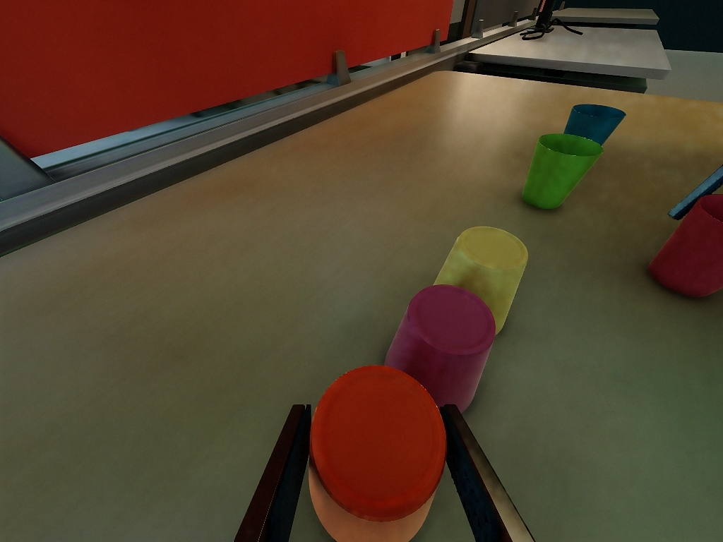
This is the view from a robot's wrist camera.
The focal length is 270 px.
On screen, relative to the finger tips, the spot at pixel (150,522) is lower.
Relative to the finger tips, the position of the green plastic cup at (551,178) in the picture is higher.
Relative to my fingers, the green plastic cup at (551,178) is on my right.
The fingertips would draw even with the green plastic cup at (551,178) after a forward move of 25 cm.
